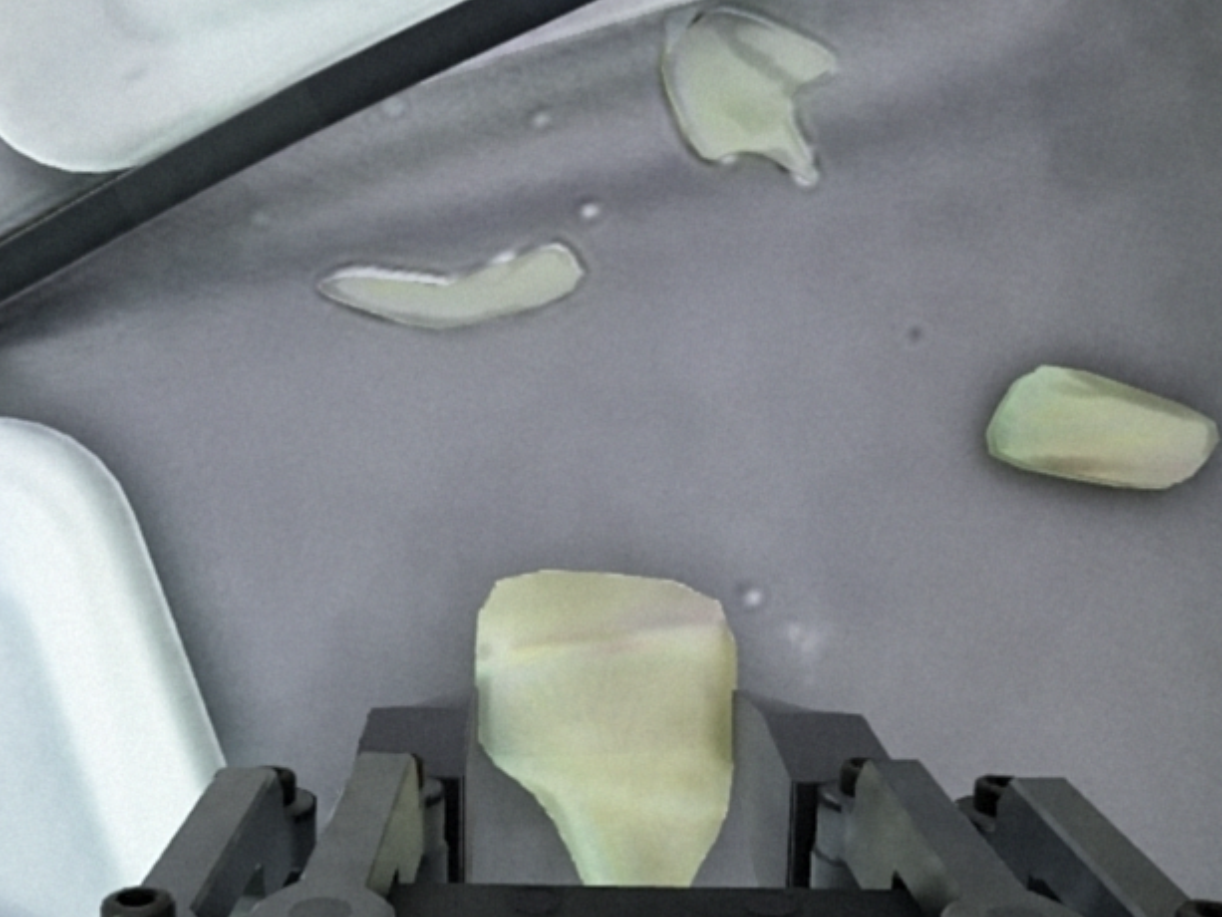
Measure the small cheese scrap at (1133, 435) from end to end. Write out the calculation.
Real span ≈ 3.6 cm
Opposite edges: (997, 408), (1211, 451)
Span in pixels = sqrt((1211 - 997)^2 + (451 - 408)^2) = 218 px
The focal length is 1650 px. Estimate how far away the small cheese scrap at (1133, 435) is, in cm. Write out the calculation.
Distance from the camera = focal length * real span / span in pixels = 1650 * 3.6 / 218 = 27.2 cm
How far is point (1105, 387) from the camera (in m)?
0.276
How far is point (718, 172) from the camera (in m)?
0.287
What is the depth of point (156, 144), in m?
0.270
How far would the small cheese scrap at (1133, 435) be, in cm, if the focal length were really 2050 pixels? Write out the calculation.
Distance from the camera = focal length * real span / span in pixels = 2050 * 3.6 / 218 = 33.9 cm
